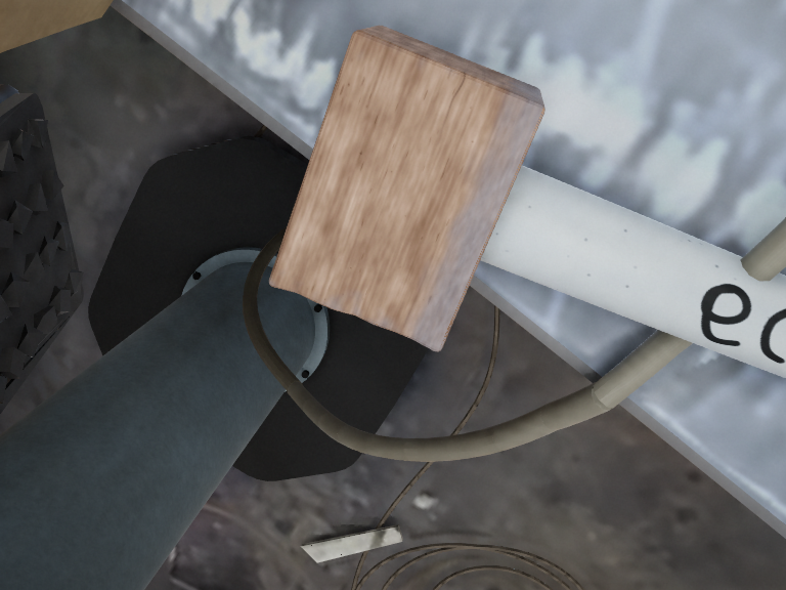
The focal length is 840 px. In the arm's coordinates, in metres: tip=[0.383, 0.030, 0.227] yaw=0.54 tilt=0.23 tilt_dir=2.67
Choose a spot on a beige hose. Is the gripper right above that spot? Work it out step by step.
Beige hose: at (582, 405)
Where the gripper would land: (519, 69)
Offset right in the picture ≈ 0.029 m
Offset up in the picture ≈ -0.126 m
Picture right, in the arm's axes = (cos(yaw), sin(yaw)) = (cos(0.54), sin(0.54)) = (0.858, 0.514)
Picture up, in the arm's axes = (-sin(yaw), cos(yaw)) = (-0.514, 0.858)
Move = offset right · picture right + offset up · picture up = 0.029 · (0.858, 0.514) + (-0.126) · (-0.514, 0.858) = (0.090, -0.093) m
New position = tip + move = (0.383, 0.030) + (0.090, -0.093) = (0.473, -0.063) m
Distance to move = √(0.090² + (-0.093)²) = 0.129 m
Lined up (within 0.02 m)? 0.129 ≥ 0.02, so no
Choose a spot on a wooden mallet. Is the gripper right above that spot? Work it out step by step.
Wooden mallet: at (427, 174)
Where the gripper would land: (519, 69)
Offset right in the picture ≈ -0.026 m
Offset up in the picture ≈ -0.029 m
Picture right, in the arm's axes = (cos(yaw), sin(yaw)) = (cos(0.54), sin(0.54)) = (0.858, 0.514)
Picture up, in the arm's axes = (-sin(yaw), cos(yaw)) = (-0.514, 0.858)
Move = offset right · picture right + offset up · picture up = -0.026 · (0.858, 0.514) + (-0.029) · (-0.514, 0.858) = (-0.007, -0.038) m
New position = tip + move = (0.383, 0.030) + (-0.007, -0.038) = (0.376, -0.008) m
Distance to move = √((-0.007)² + (-0.038)²) = 0.039 m
Lined up (within 0.02 m)? 0.039 ≥ 0.02, so no
